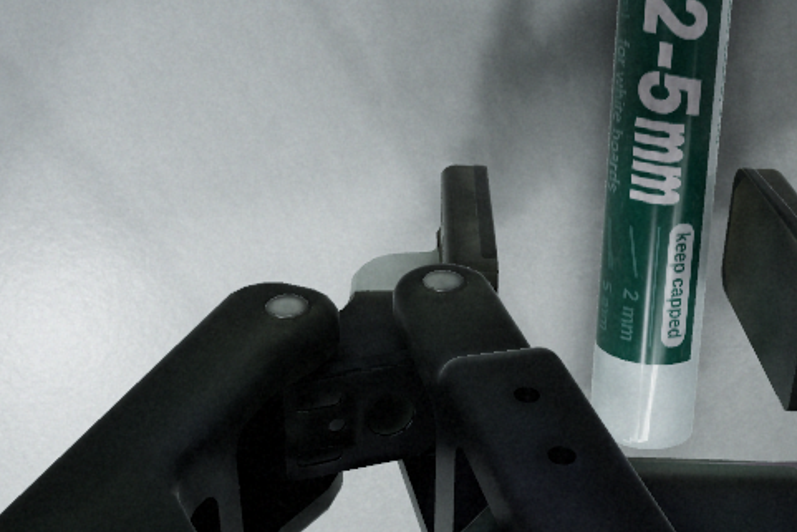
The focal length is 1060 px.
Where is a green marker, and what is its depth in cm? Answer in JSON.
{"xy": [680, 52], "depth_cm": 16.2}
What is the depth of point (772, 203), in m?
0.15
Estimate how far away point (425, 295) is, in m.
0.12
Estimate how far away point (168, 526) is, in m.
0.09
